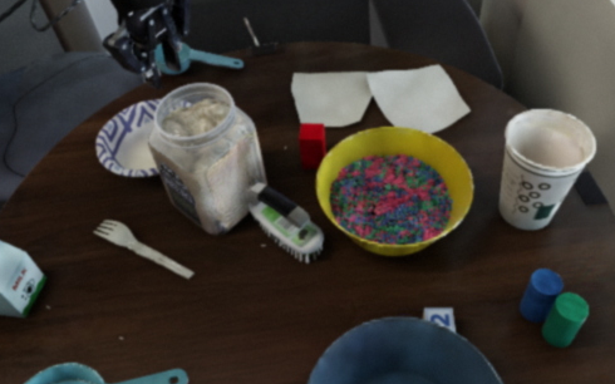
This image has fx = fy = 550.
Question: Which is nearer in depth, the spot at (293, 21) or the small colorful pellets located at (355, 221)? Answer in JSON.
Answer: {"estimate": "small colorful pellets located at (355, 221)"}

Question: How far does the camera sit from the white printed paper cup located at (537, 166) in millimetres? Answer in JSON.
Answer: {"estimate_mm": 549}

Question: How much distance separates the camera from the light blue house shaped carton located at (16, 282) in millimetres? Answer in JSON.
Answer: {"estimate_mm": 608}

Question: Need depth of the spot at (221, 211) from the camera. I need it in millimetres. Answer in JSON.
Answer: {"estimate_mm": 646}

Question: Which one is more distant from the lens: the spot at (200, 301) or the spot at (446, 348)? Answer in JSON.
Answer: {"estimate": "spot at (200, 301)"}

